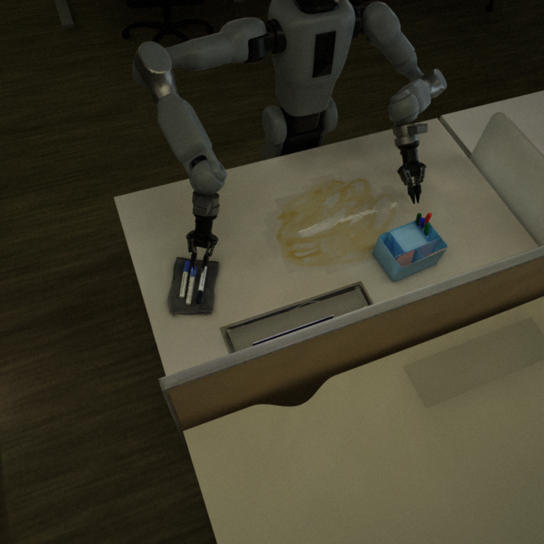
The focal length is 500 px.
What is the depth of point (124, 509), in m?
1.983
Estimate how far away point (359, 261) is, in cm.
172.1
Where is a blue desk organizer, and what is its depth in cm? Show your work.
Position in the image: (392, 245)
Opposite edges: (378, 262), (440, 235)
Size in pixels = √((440 - 378)² + (262 - 235)²) = 68 px
Actual size ≈ 22.5 cm
Depth = focal length · actual size / size in pixels = 500 · 22.5 / 68 = 165.4 cm
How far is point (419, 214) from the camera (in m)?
1.672
